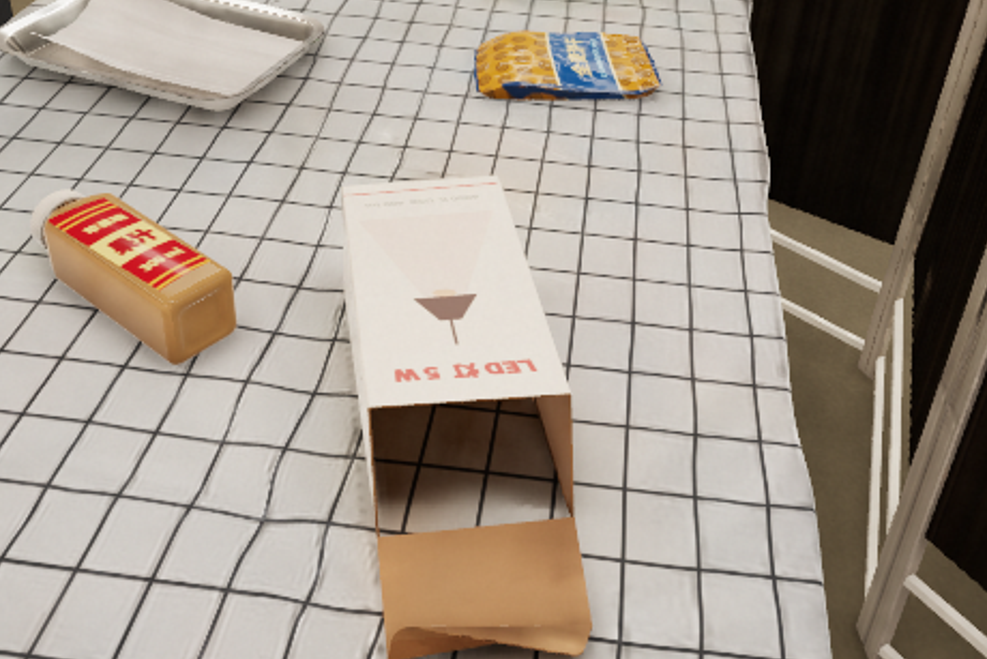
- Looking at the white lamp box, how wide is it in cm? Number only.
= 10.6
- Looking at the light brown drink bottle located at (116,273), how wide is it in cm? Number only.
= 6.5
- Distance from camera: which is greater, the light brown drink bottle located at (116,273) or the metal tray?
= metal tray
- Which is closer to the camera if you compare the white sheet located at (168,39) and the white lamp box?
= white lamp box
